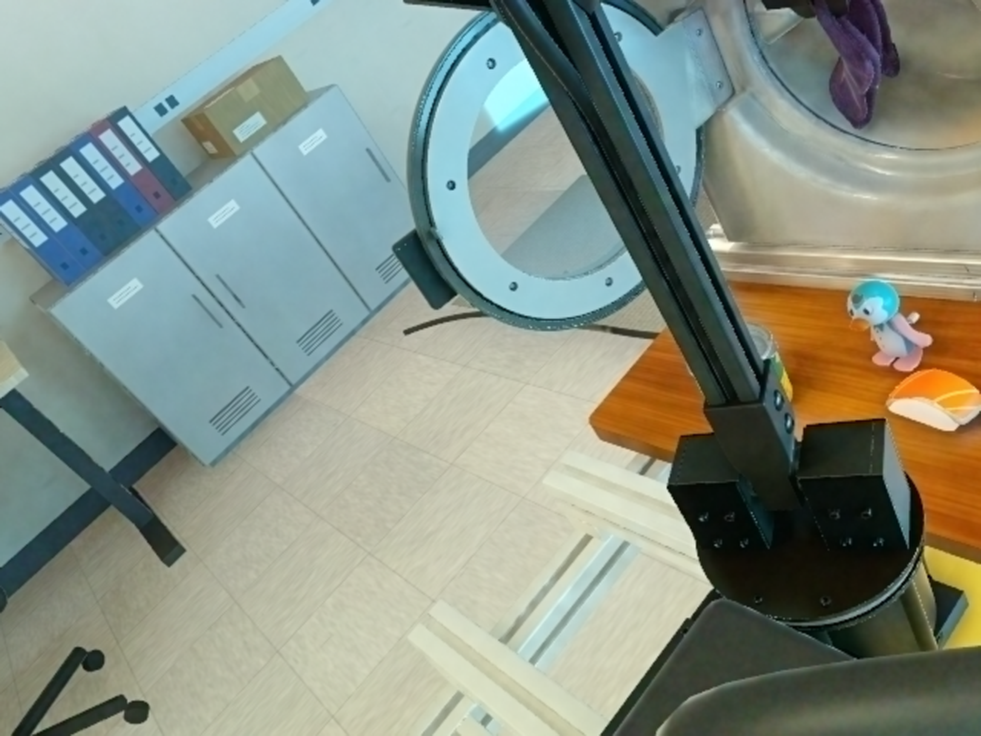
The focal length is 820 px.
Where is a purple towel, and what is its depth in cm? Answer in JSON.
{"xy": [848, 82], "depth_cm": 60.9}
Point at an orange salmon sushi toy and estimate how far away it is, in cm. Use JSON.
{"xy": [938, 394], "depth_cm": 52.2}
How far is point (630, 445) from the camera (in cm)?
69.7
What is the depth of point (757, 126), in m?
0.650
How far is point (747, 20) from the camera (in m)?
0.621
